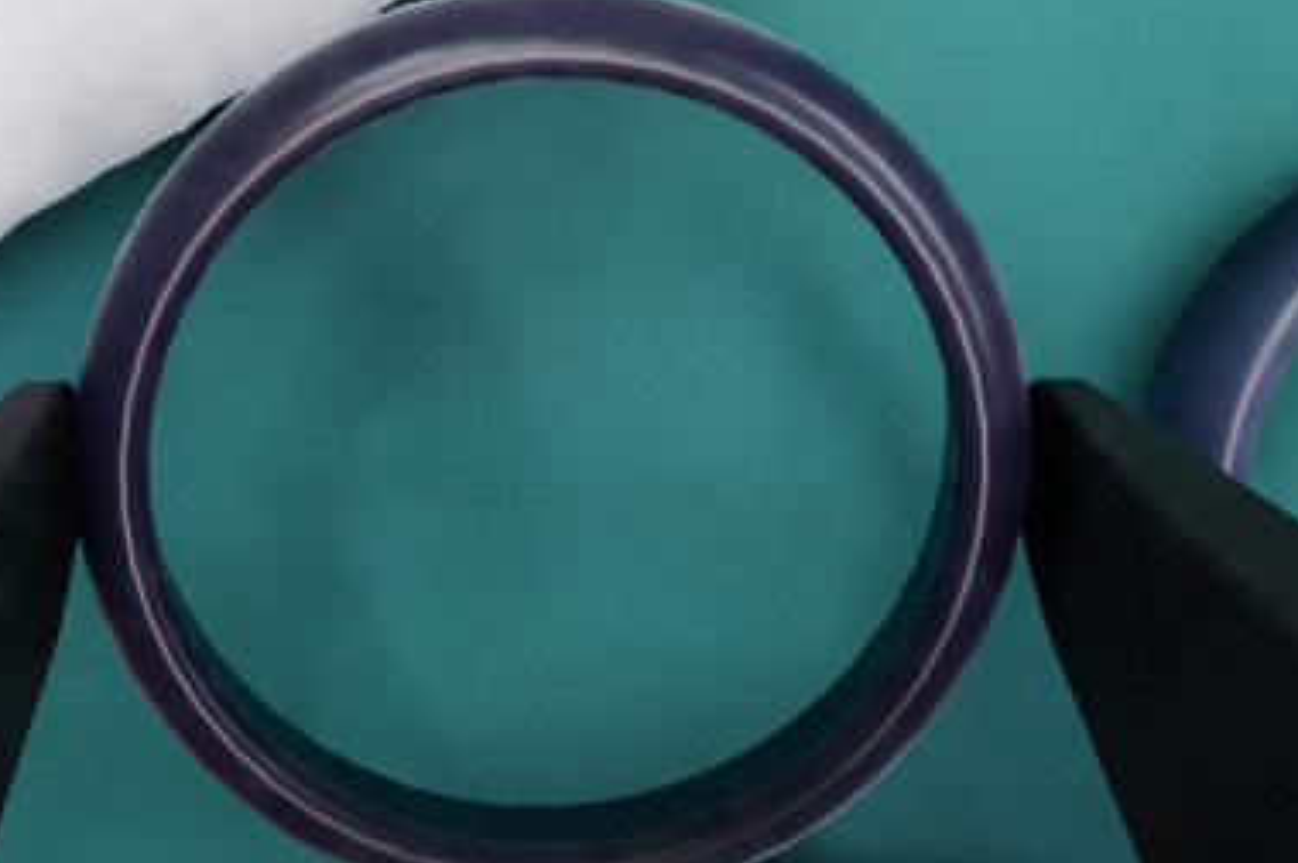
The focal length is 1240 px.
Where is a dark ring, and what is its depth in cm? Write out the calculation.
Location: (984, 446)
Edge pixels: (216, 780), (883, 113)
Size in pixels = √((883 − 216)² + (780 − 113)²) = 943 px
Physical size ≈ 7.6 cm
Depth = focal length × physical size ÷ size in pixels = 1240 × 7.6 ÷ 943 = 10.0 cm
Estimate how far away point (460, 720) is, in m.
0.167
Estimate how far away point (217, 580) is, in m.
0.163
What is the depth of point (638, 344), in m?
0.157
